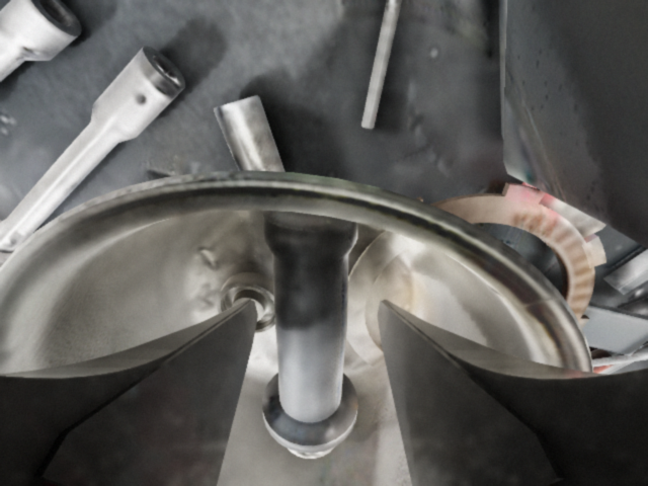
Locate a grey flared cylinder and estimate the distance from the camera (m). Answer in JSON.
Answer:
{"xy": [312, 385], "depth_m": 0.129}

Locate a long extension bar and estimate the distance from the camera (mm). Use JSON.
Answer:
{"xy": [118, 116], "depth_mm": 118}

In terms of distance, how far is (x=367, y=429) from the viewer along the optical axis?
162 mm

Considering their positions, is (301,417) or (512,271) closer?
(512,271)

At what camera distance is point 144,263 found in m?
0.119

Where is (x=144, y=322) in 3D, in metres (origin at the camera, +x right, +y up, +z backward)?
(-0.081, -0.036, -0.137)

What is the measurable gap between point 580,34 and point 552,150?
0.029 metres

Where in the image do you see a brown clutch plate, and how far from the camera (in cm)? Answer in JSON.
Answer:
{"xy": [574, 255], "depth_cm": 13.4}

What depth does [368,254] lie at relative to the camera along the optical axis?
13.6 cm

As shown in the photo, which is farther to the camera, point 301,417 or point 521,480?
point 301,417

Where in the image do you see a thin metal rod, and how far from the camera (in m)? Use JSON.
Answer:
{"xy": [380, 62], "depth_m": 0.119}

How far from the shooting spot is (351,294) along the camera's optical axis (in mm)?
147

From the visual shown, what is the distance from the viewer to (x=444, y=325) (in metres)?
0.143

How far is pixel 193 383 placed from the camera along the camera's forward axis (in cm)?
7.2

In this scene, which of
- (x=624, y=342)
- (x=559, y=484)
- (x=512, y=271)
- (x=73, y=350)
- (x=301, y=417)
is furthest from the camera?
(x=624, y=342)

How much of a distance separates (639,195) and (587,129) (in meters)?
0.020

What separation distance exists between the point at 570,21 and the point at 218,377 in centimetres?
12.7

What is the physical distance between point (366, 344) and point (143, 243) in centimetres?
11.7

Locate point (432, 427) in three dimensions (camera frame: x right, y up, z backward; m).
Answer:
(0.026, -0.044, -0.071)

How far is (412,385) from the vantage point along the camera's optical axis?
0.280 ft

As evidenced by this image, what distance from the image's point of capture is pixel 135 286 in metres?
0.123
